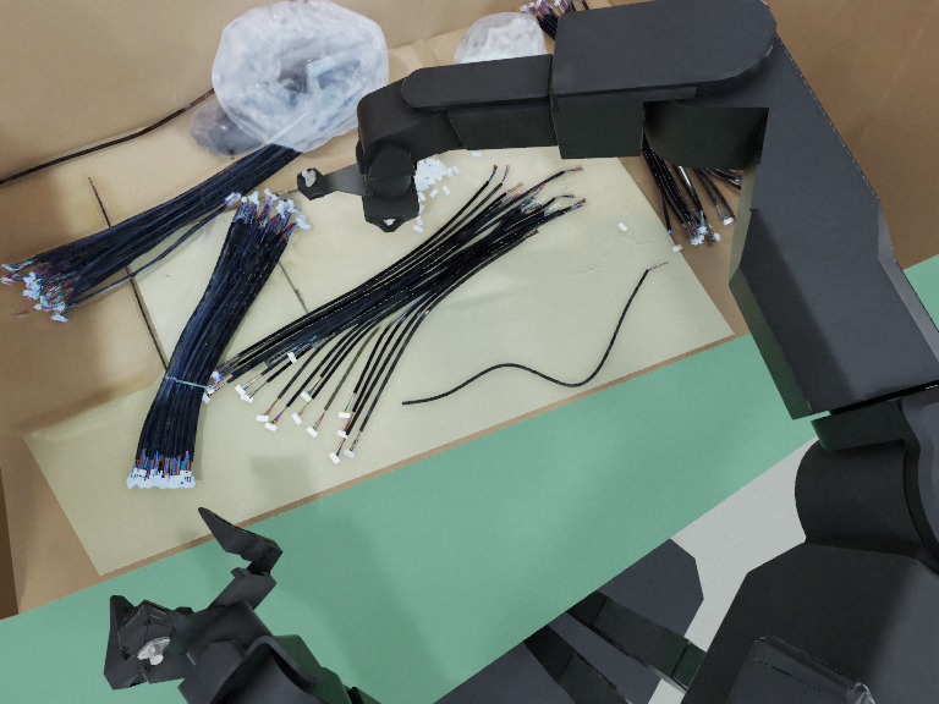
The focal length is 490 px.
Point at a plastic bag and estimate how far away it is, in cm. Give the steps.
Position in the image: (306, 76)
Edge pixels: (212, 85), (388, 67)
Span in the image = sqrt((388 - 212)^2 + (85 - 67)^2) = 177 px
Physical span: about 23.5 cm
Depth = focal length * physical span / span in the image = 490 * 23.5 / 177 = 65.1 cm
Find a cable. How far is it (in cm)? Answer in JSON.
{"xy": [454, 287], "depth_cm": 69.7}
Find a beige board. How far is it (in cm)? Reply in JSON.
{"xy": [572, 309], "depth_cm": 72.0}
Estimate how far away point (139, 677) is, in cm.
42.1
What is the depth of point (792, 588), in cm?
30.3
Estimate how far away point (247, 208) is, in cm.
64.6
